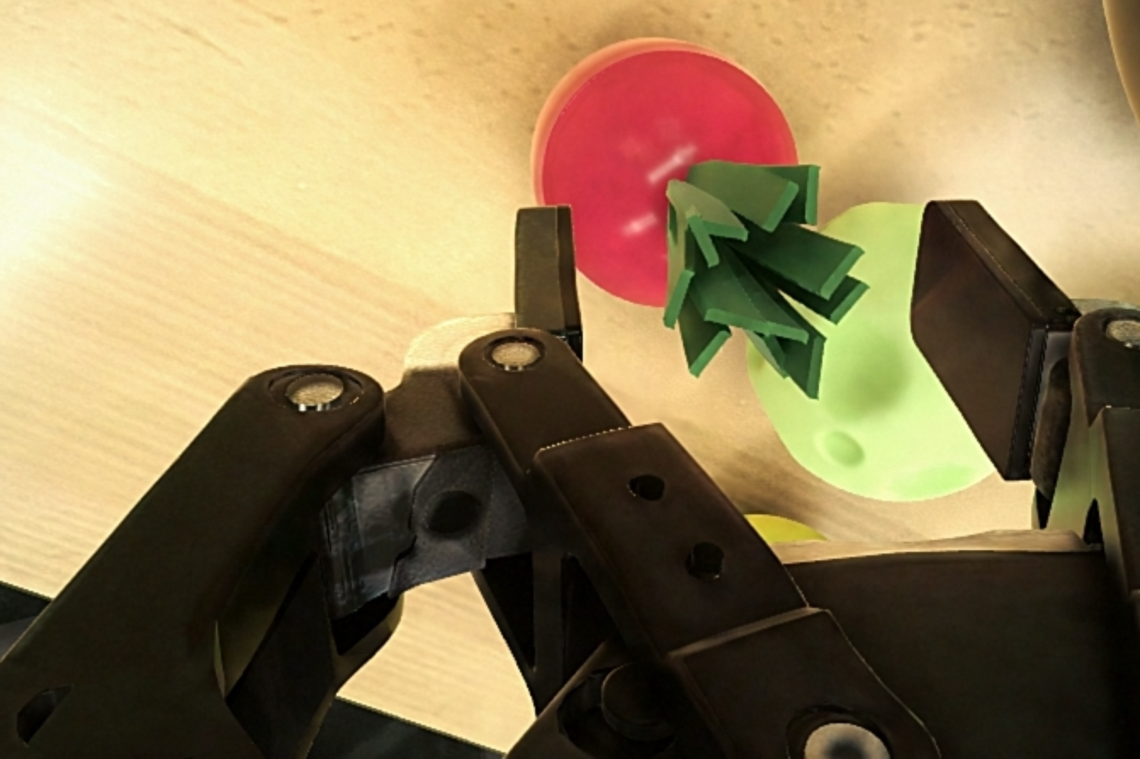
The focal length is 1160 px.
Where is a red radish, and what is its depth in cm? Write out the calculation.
Location: (629, 167)
Edges: (644, 305), (795, 141)
Apparent size = √((795 − 644)² + (305 − 141)²) = 223 px
True size ≈ 4.2 cm
Depth = focal length × true size / apparent size = 1160 × 4.2 / 223 = 21.8 cm
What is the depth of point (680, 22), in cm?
25.0
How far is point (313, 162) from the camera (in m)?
0.254
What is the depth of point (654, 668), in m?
0.077
